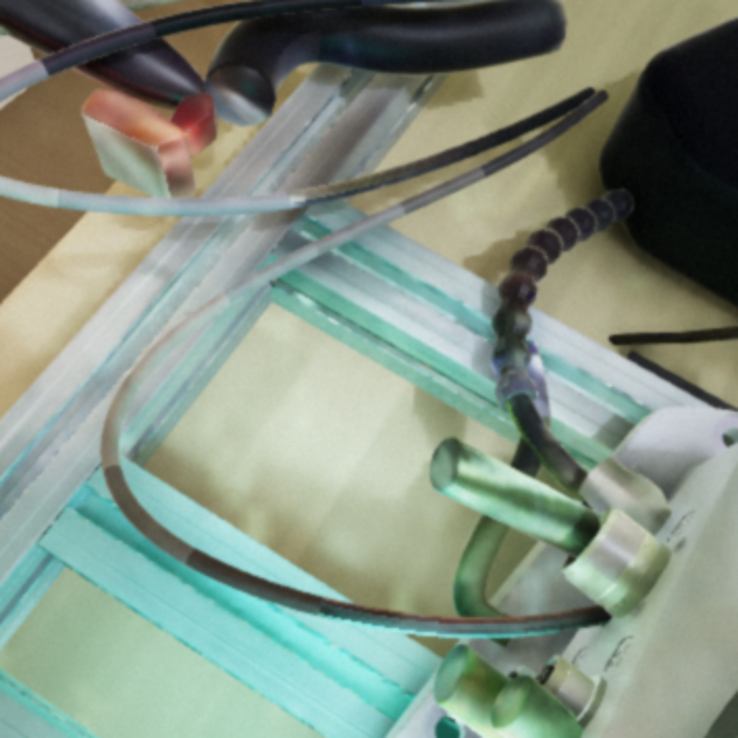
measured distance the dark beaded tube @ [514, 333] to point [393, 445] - 6.8 centimeters
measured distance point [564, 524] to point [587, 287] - 17.1 centimeters
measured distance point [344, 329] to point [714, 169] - 15.3 centimeters
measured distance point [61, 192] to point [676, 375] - 24.3 centimeters
